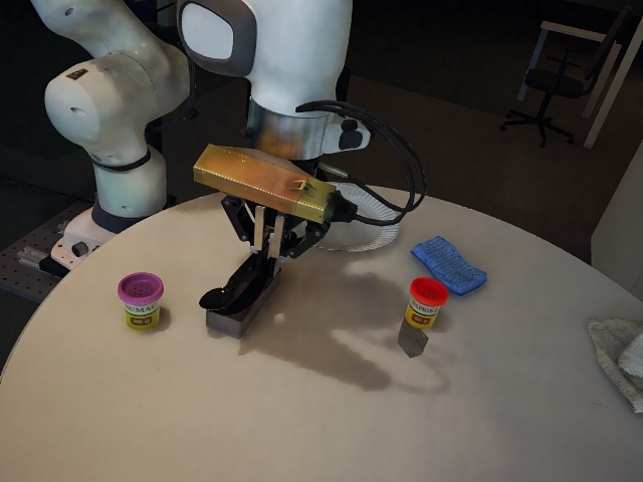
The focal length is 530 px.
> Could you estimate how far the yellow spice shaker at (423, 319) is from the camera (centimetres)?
Close to 70.8 cm.
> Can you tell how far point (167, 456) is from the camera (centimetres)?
I'd say 51.5 cm.
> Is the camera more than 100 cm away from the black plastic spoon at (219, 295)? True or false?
False
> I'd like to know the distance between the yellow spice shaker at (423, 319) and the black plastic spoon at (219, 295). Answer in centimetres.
About 27.1 cm.
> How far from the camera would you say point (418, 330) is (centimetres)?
It's roughly 71.5 cm from the lens.
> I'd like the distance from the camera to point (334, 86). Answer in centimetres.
It's 51.9 cm away.
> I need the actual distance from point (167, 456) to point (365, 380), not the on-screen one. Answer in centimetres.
The distance is about 23.8 cm.
